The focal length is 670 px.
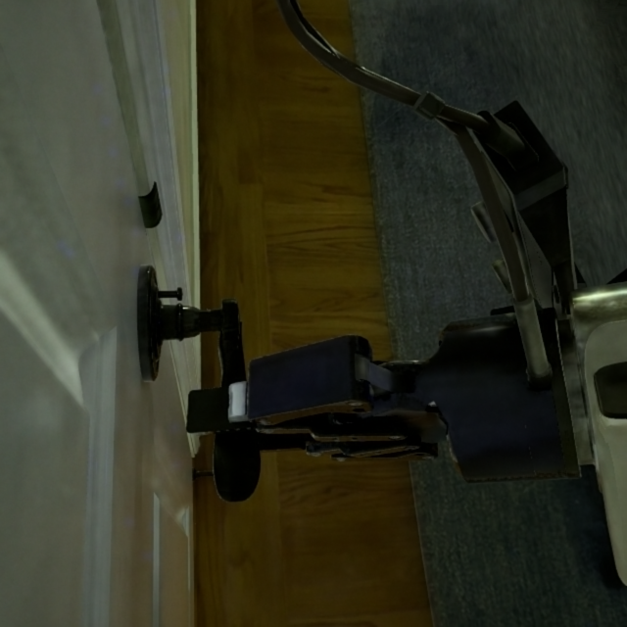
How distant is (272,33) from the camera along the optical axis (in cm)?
162.1

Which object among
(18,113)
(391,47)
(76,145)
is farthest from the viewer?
(391,47)

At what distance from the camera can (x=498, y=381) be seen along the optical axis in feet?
0.88

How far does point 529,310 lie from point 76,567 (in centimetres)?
16.3

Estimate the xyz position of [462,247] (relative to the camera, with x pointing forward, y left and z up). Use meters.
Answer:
(1.472, -0.327, 0.145)

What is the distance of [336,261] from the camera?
1427 millimetres

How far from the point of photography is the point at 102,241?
0.793 ft

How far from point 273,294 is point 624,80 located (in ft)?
3.54

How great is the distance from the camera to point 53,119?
170 millimetres

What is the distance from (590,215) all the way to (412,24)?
64.5 cm

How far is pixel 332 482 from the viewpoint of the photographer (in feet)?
4.14

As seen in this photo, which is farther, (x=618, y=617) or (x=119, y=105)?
(x=618, y=617)

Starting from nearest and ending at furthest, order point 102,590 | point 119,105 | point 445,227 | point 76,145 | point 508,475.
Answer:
1. point 76,145
2. point 102,590
3. point 508,475
4. point 119,105
5. point 445,227

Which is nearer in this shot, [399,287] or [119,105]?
[119,105]

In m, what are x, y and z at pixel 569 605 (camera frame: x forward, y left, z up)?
(1.233, -0.469, -0.536)

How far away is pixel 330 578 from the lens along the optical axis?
1202 millimetres

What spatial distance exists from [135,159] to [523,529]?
1.15 meters

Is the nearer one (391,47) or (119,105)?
(119,105)

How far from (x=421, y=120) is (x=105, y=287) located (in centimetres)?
144.3

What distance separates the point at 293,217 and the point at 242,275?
0.18 metres

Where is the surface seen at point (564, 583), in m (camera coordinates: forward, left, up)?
(1.246, -0.465, -0.500)

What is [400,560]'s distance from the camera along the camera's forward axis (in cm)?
122.8

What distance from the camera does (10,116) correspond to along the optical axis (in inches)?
5.55
